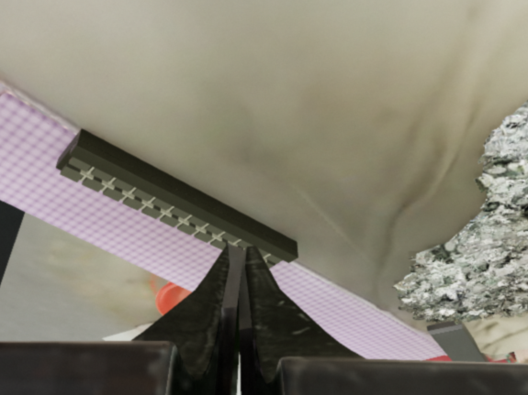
Operator: how far forward along the gripper's pointing direction is the dark narrow bar at (122, 172) relative to the finger tips
Robot: 2.8cm
Operator: Checking alignment with the dark narrow bar at (122, 172): does the arm go left or right?
Robot: left
